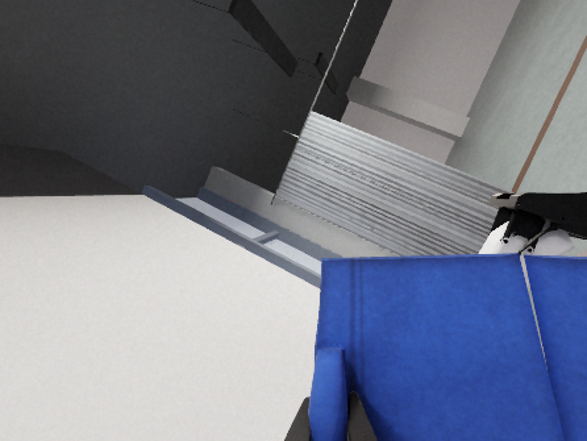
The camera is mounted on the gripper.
In camera coordinates, the surface at <536, 231> has a depth of 11.4 inches.
By my estimate, the surface at <487, 296> is 3.6 inches from the camera.
Measured from the camera, the surface at <442, 395> is 3.7 inches away.
From the viewpoint of this photo, the surface at <396, 300> is 4.1 inches away.
The z-distance from the camera to the surface at <507, 428> is 3.3 inches.
The distance from the surface at <396, 300> to the surface at <442, 395> is 1.3 inches.
